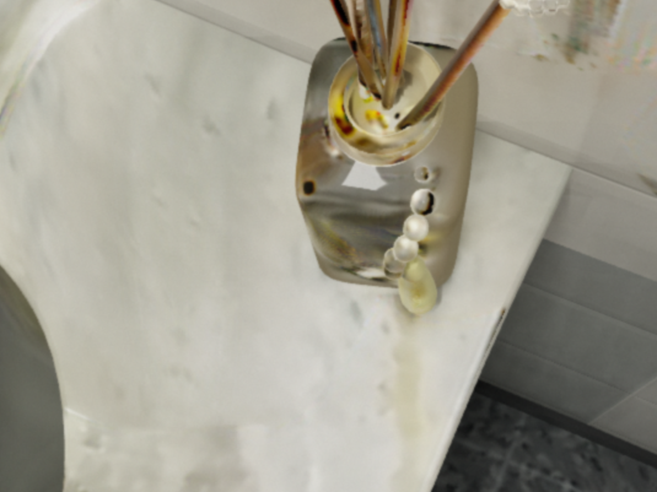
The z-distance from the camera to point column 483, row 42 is 0.313m.
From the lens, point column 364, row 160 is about 0.409m away.
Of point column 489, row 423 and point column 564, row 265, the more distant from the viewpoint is point column 489, row 423.
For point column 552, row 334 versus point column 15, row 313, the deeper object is point column 552, row 334.
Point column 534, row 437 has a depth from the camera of 1.319m.
